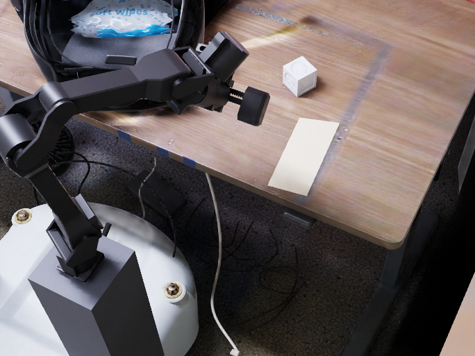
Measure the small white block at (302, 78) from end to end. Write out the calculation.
True size: about 7.9 cm
Edges: (287, 63), (312, 88)
Size in pixels = sqrt((312 - 287)^2 + (88 - 63)^2) = 35 px
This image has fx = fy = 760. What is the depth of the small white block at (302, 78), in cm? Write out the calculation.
Distance from the camera = focal length * true size / size in pixels = 760 * 7.9 / 35 = 171.5 cm
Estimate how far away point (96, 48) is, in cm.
163.6
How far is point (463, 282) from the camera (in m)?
2.394
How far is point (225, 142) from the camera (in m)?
1.588
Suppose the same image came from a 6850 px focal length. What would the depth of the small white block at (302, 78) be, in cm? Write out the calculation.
Distance from the camera = focal length * true size / size in pixels = 6850 * 7.9 / 35 = 1546.1 cm
